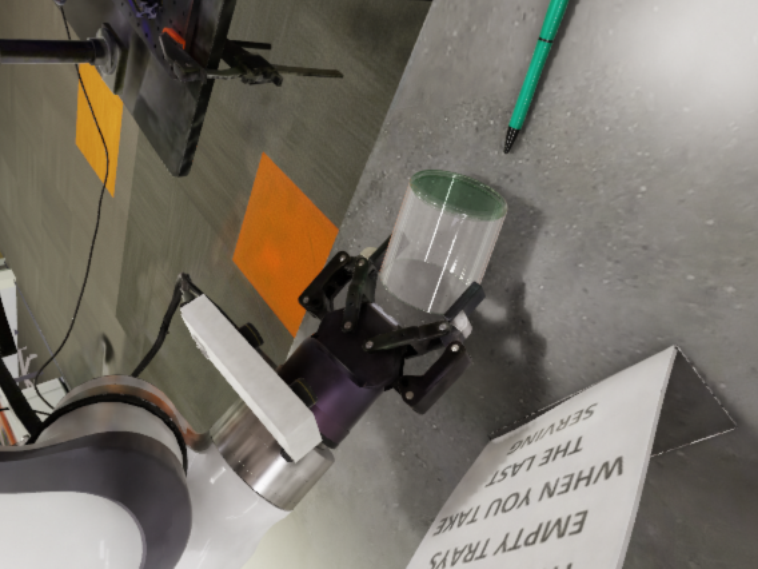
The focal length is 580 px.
### Measure the width of the clear glass seen at (422, 269) from the image.
The clear glass seen at (422, 269) is approximately 3.0 inches in width.

### what depth is the green pen at
From where the picture was taken, the green pen is about 15.5 inches away.

### Tell me how long the clear glass seen at (422, 269) is, end to end.
Lengthwise, the clear glass seen at (422, 269) comes in at around 4.5 inches.

